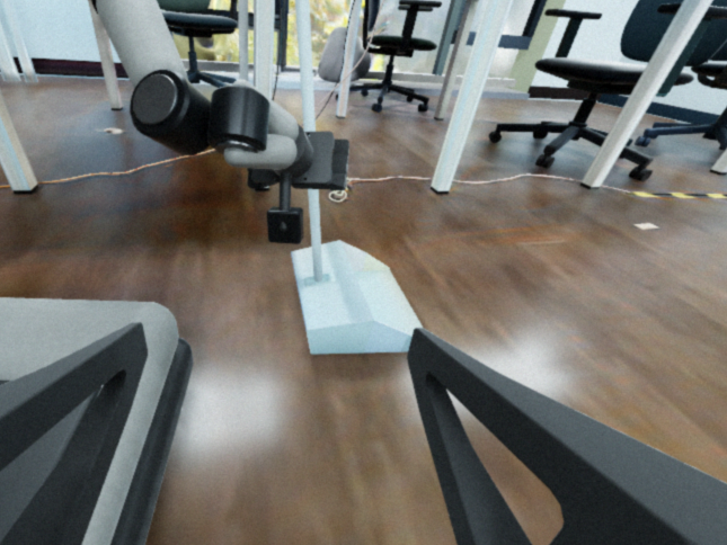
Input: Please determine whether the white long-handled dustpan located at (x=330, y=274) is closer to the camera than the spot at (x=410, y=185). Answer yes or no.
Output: yes
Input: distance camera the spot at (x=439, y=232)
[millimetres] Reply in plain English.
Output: It's 1056 millimeters away.
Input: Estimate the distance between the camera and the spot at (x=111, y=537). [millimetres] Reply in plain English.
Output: Maybe 254 millimeters.
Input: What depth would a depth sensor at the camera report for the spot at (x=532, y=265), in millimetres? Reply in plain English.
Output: Its depth is about 999 millimeters.
